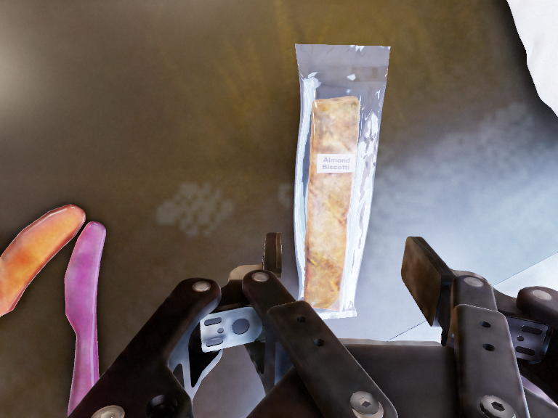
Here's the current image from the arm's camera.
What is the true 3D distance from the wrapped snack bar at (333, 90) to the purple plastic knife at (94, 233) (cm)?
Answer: 16.6
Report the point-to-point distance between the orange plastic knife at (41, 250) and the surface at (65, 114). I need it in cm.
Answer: 8.8
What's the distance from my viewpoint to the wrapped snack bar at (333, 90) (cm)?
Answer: 18.5
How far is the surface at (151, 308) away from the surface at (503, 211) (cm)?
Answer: 23.5
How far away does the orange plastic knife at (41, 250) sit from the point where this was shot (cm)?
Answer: 23.0
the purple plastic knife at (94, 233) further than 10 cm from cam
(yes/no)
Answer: Yes.
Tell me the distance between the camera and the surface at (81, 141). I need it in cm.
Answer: 21.1
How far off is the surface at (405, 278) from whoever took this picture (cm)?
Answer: 16.5
